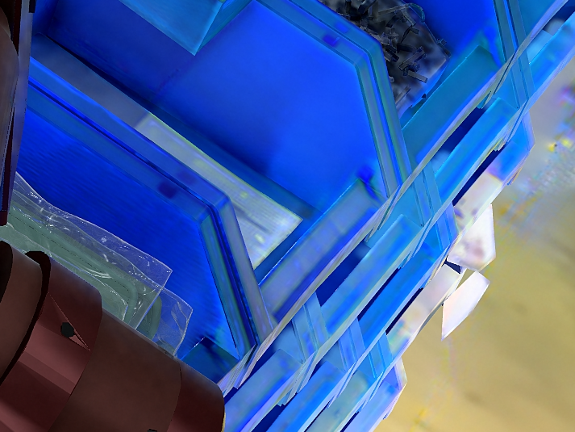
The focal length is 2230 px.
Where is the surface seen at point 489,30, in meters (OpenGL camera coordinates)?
(0.090, 0.082, -0.989)

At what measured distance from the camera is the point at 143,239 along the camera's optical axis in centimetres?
81.0

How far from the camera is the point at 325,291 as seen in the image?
105.5 centimetres

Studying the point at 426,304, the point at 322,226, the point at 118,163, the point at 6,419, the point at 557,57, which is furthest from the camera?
the point at 426,304

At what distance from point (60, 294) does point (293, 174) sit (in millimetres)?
359

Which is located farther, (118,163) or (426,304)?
(426,304)

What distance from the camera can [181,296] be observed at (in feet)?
2.678

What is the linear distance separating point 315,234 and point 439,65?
0.475 feet

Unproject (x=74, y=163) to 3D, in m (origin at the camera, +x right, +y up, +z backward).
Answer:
(-0.077, 0.019, -0.807)

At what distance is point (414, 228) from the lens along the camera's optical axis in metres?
1.064

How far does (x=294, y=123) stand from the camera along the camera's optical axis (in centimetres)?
91.1

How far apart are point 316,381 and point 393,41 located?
8.70 inches

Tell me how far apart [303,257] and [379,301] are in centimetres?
32.2

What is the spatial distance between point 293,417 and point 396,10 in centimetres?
22.9

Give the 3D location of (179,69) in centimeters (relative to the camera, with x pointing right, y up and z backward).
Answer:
(-4.5, 6.1, -92.6)

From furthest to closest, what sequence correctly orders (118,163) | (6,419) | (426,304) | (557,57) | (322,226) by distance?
(426,304) → (557,57) → (322,226) → (118,163) → (6,419)

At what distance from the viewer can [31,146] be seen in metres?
0.812

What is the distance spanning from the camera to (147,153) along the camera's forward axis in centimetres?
80.9

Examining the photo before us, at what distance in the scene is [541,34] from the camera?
1.262 m

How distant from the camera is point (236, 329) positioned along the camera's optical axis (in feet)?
2.677

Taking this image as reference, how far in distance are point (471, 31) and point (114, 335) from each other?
17.50 inches

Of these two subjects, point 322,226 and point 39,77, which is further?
point 322,226

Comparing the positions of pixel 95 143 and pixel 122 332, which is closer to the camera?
pixel 122 332
